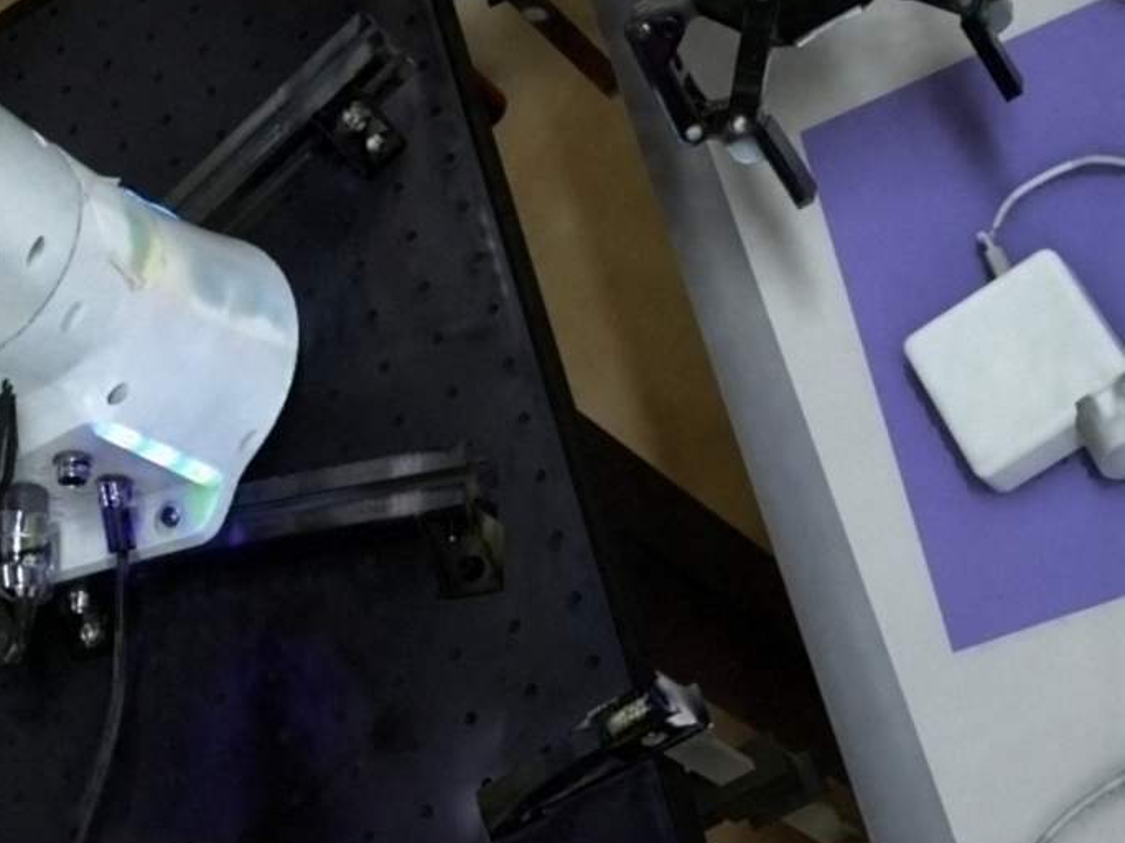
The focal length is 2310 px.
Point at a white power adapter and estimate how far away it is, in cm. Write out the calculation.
Location: (1022, 382)
Endpoints: (958, 444), (1118, 340)
Size in the image = √((1118 − 958)² + (444 − 340)²) = 191 px
True size ≈ 7.4 cm
Depth = focal length × true size / size in the image = 2310 × 7.4 / 191 = 89.5 cm
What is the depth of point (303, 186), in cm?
115.4
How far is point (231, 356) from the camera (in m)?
1.038
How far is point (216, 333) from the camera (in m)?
1.032
